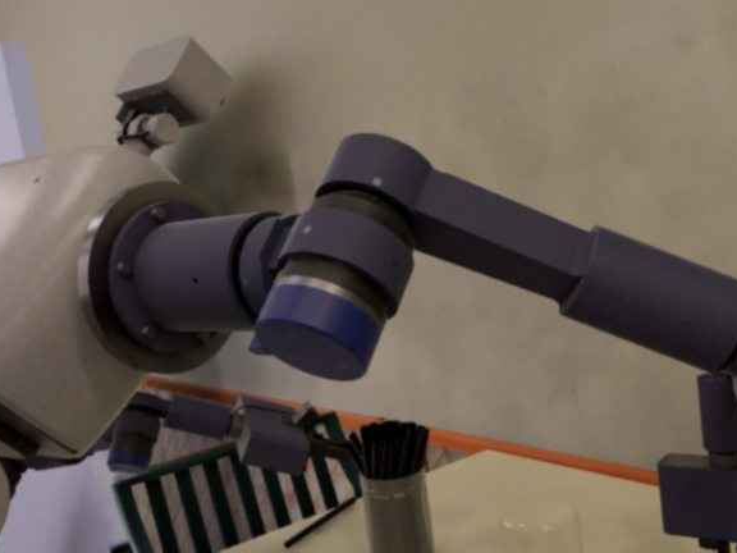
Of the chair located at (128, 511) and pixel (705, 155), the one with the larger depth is the chair located at (128, 511).
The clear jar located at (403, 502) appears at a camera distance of 1.3 m.
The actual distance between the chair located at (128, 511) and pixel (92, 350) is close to 1.0 m.
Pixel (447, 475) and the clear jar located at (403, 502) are 0.4 m apart.
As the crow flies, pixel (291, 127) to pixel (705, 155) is 1.1 m.
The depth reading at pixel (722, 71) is 1.4 m.
